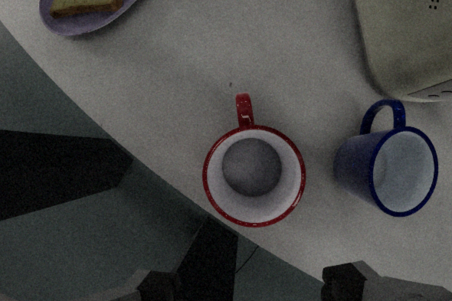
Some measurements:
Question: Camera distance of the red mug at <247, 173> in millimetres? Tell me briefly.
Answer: It's about 263mm away.

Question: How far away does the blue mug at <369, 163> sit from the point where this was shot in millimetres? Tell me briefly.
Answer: The camera is 179mm from the blue mug at <369, 163>.

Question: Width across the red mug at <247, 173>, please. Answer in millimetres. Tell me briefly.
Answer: Approximately 70mm.

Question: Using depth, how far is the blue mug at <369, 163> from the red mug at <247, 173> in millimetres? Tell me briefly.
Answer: Estimated: 127mm.

